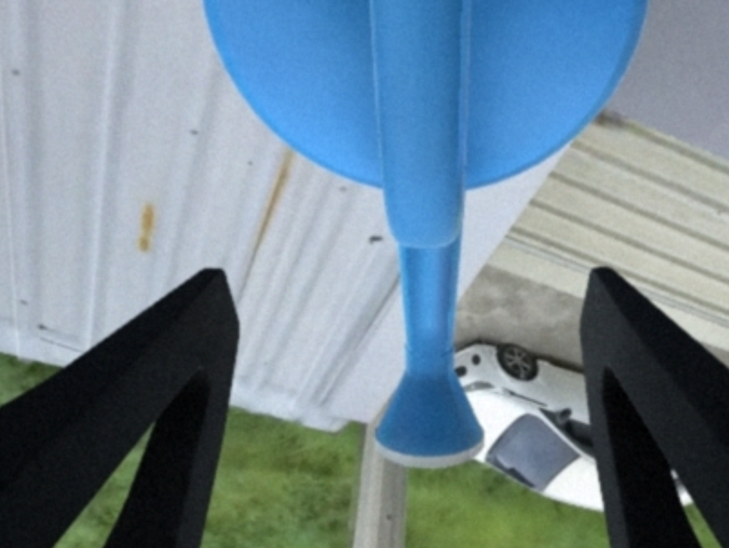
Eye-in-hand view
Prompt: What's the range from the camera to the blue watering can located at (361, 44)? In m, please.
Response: About 0.177 metres

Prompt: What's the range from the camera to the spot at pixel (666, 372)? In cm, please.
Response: About 6.4 centimetres

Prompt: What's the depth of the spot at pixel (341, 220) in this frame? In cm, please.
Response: About 168.4 centimetres

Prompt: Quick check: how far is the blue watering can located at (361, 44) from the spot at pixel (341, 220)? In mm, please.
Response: About 1510 millimetres

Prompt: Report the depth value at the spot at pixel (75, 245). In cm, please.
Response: About 188.9 centimetres

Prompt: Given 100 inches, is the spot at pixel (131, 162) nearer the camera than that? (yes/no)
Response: Yes

